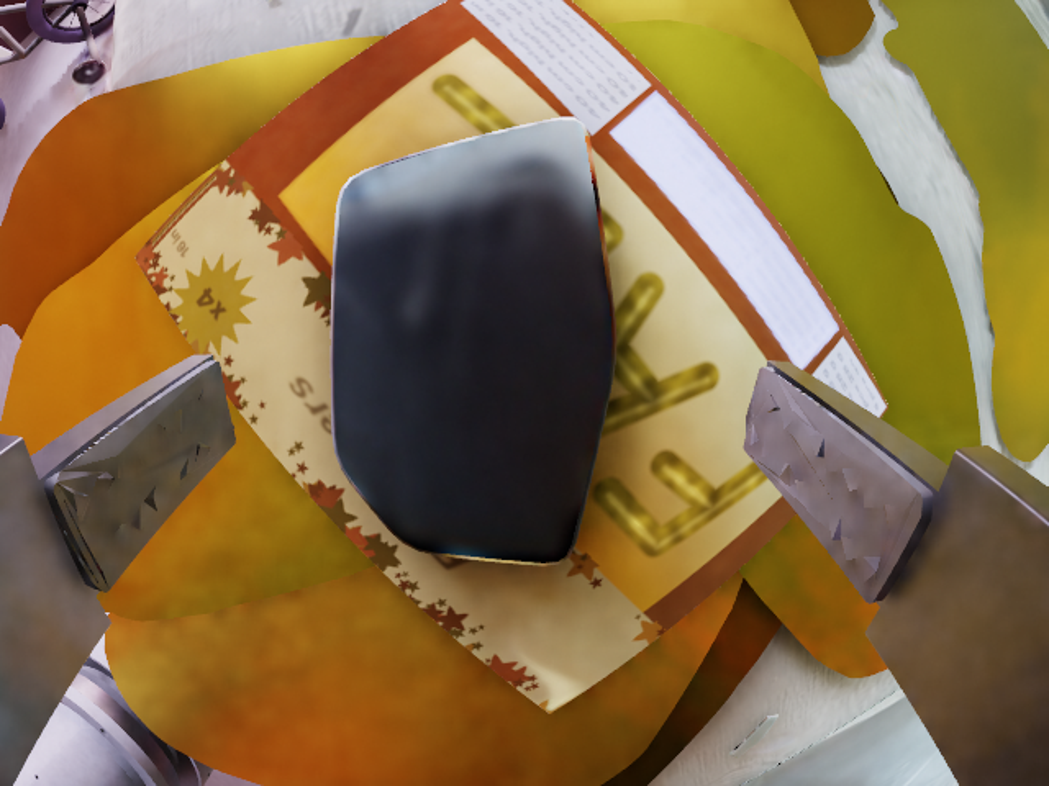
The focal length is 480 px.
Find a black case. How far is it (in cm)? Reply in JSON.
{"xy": [417, 298], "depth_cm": 10.6}
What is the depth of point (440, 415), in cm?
10.9
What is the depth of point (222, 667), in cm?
13.7
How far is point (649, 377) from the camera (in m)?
0.13
